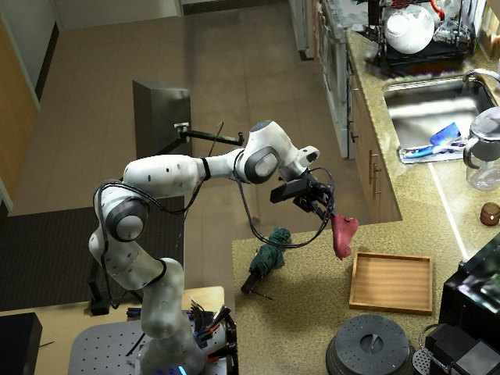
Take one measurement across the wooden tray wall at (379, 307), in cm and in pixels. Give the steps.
Physical size ≈ 24.2 cm
Edge pixels: (351, 305), (431, 312)
Size in pixels = √((431 - 351)² + (312 - 305)²) = 80 px
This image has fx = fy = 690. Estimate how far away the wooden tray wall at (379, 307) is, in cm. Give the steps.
Distance from the camera = focal length × physical size / size in pixels = 690 × 24.2 / 80 = 208.7 cm
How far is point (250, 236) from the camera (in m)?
3.632
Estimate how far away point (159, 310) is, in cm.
188.7
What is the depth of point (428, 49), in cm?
315.2
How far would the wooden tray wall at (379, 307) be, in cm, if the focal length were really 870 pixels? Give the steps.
Distance from the camera = focal length × physical size / size in pixels = 870 × 24.2 / 80 = 263.2 cm
